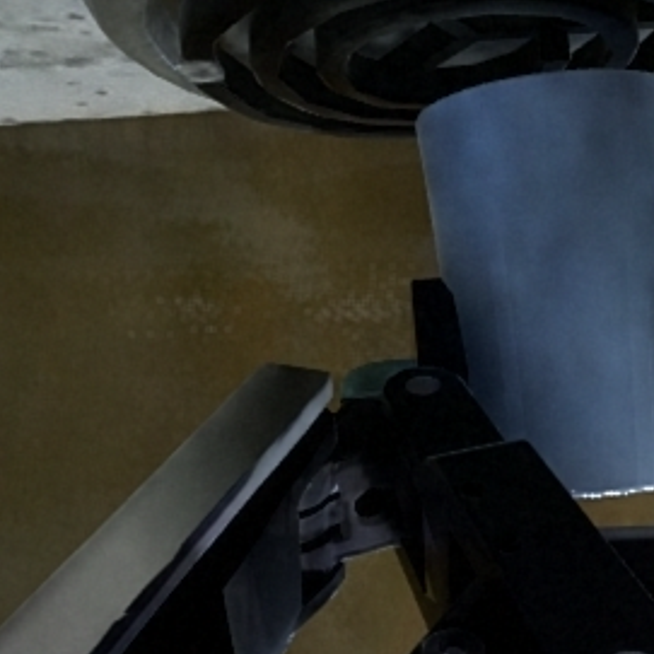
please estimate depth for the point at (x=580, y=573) 0.081 m
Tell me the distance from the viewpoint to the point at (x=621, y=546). 0.093 m
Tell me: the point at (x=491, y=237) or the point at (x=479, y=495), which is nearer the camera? the point at (x=479, y=495)
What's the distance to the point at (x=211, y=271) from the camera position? 0.245 m
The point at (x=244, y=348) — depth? 0.243 m
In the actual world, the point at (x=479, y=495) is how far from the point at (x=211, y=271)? 0.160 m
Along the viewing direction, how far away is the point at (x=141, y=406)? 0.245 m
